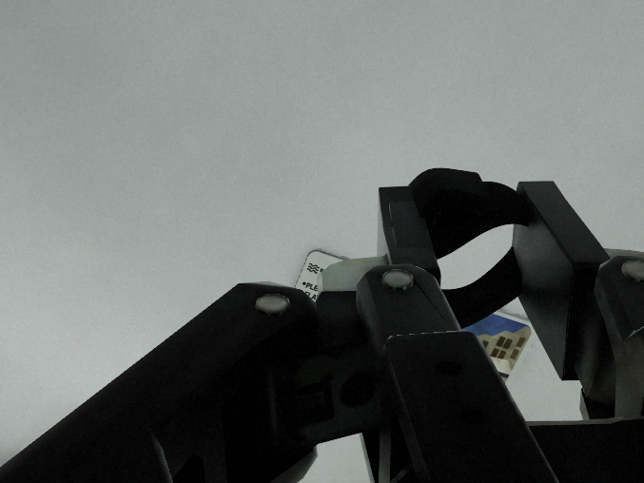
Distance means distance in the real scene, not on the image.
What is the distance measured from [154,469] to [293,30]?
19.3 centimetres

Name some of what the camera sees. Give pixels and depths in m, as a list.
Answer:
- black band (458, 195): 0.154 m

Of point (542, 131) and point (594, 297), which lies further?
point (542, 131)

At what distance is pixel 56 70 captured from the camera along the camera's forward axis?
266 millimetres

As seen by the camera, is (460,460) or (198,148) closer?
(460,460)

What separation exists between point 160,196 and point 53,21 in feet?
0.202

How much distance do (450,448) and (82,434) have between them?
0.039 metres

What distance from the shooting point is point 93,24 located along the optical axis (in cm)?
26.0

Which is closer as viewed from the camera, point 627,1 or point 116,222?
point 627,1

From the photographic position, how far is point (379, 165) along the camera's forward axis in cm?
28.2

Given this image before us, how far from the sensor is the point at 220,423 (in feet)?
0.356

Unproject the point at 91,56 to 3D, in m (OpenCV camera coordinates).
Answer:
(-0.069, -0.055, 0.264)

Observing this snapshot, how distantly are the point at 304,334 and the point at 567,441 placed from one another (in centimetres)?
3.8

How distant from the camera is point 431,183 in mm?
160

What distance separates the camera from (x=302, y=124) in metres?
0.275

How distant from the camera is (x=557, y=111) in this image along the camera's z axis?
0.908 ft

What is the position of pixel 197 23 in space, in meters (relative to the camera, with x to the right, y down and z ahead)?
(-0.037, -0.065, 0.261)

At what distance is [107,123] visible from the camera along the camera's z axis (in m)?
0.273
